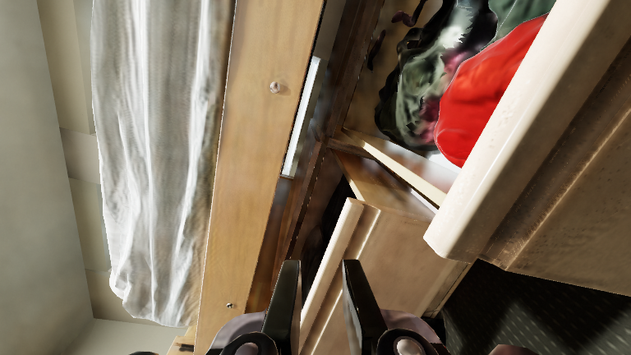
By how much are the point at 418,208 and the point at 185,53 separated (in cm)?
43.1

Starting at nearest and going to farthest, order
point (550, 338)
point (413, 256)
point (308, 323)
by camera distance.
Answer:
point (413, 256), point (308, 323), point (550, 338)

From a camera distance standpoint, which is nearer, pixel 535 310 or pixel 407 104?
pixel 407 104

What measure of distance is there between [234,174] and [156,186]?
5.72 inches

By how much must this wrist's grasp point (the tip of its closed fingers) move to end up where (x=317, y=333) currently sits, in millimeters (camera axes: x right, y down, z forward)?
(1, 234, 277)

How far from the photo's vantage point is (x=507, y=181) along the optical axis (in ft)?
0.318

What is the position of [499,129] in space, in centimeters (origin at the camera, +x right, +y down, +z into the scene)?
(8.7, -2.3, 9.7)

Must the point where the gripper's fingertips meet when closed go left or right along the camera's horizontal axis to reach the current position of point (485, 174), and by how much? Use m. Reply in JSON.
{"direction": "right", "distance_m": 0.079}

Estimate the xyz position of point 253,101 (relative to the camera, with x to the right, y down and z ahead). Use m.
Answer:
(-0.094, -0.115, 0.309)

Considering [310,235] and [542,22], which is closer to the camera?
[542,22]

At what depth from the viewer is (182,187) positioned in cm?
37.5

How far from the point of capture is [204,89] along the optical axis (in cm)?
29.5

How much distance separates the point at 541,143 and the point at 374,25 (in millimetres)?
944

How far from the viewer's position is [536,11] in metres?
0.207

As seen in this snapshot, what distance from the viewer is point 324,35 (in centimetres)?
166.5

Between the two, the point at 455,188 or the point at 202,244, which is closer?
the point at 455,188

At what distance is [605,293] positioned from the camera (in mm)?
500

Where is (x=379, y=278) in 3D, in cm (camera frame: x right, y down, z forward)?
(10.0, 15.6, 31.7)

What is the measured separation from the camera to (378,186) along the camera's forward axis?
40.1cm

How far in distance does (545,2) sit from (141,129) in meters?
0.535

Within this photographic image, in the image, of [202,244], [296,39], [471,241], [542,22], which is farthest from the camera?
[202,244]

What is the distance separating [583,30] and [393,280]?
1.072 ft

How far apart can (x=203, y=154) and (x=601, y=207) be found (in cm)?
41.0

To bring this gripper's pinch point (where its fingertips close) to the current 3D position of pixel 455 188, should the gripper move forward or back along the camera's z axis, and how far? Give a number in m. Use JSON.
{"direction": "forward", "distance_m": 0.027}

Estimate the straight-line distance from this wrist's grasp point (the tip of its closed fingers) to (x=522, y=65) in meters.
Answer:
0.132

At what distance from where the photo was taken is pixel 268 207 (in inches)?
15.23

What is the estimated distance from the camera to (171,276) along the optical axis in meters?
0.476
